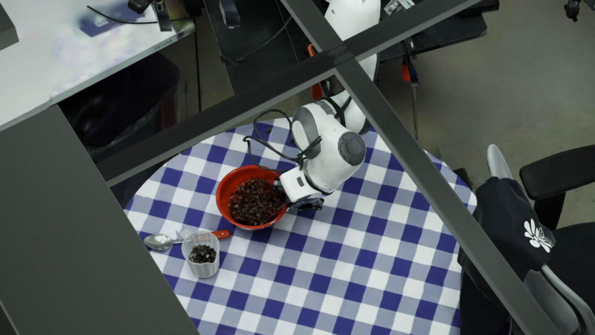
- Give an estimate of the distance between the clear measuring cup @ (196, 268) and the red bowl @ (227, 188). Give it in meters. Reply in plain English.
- The estimated distance from the red bowl @ (227, 188) to the clear measuring cup @ (196, 268) is 0.2 metres.
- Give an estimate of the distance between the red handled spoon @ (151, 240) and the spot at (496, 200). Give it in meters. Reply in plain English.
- The estimated distance from the spot at (496, 200) to the red handled spoon @ (151, 240) is 0.8 metres.
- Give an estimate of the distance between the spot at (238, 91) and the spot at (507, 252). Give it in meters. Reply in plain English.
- The estimated distance from the spot at (507, 252) to the spot at (238, 91) is 0.8 metres.
